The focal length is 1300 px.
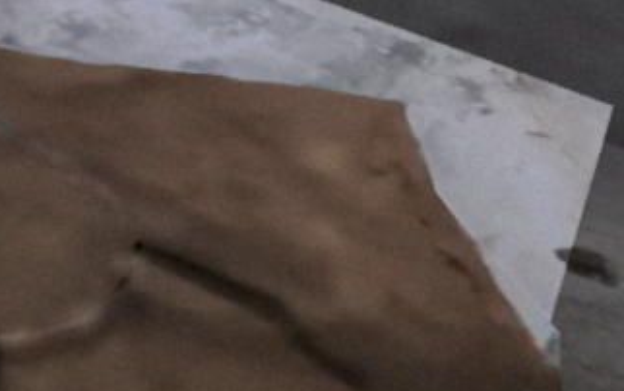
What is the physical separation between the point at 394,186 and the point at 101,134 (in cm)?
7.2

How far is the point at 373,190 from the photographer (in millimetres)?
316

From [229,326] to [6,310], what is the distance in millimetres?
45

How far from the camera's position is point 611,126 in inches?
62.12

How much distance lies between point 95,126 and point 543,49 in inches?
57.40

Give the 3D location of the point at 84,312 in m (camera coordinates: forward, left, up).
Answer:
(0.251, 0.044, -0.023)

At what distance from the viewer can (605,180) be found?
146.2cm

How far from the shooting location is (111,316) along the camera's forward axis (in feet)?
0.830

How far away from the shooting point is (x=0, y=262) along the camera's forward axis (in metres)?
0.256

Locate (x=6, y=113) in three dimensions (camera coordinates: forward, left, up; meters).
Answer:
(0.299, 0.071, 0.019)

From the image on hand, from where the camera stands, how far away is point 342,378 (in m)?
0.255

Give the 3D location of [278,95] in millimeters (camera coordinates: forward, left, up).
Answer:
(338, 9, 26)

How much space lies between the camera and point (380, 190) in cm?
31.6

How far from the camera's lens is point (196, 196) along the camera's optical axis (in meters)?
0.293

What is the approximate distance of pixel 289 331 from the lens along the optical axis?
26.4 centimetres

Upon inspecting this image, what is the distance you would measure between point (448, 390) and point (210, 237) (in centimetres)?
6.1
